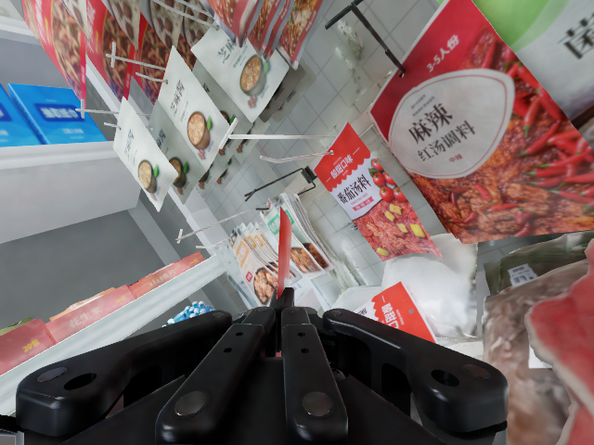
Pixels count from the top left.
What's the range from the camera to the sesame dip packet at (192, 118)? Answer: Around 0.384 m
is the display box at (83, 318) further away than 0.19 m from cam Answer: Yes
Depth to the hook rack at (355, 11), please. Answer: Around 0.174 m
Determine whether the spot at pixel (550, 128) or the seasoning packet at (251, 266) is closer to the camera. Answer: The spot at pixel (550, 128)
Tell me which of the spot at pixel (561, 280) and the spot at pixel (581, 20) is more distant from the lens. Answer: The spot at pixel (561, 280)
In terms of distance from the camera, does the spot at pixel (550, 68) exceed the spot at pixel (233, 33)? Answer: No
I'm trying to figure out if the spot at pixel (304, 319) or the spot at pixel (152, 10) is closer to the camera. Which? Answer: The spot at pixel (304, 319)
